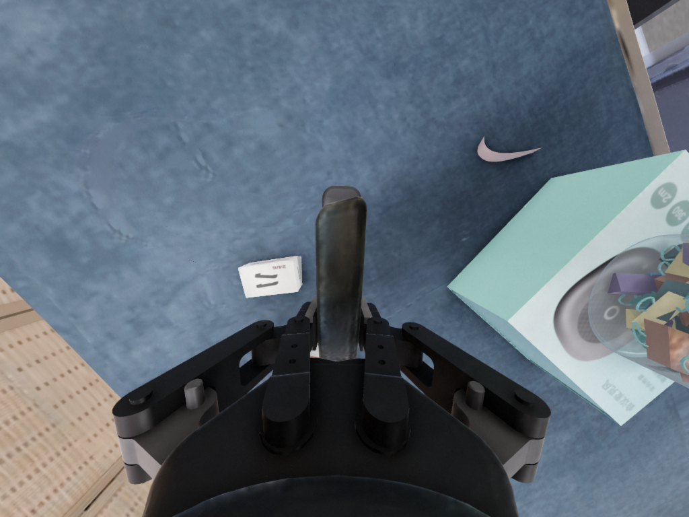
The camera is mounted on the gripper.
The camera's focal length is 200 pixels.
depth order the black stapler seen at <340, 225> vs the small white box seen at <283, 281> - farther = the small white box
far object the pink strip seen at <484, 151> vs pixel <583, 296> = the pink strip seen at <484, 151>
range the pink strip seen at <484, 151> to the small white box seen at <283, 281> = 0.27m
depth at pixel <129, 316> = 0.25m
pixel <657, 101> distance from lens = 0.30m
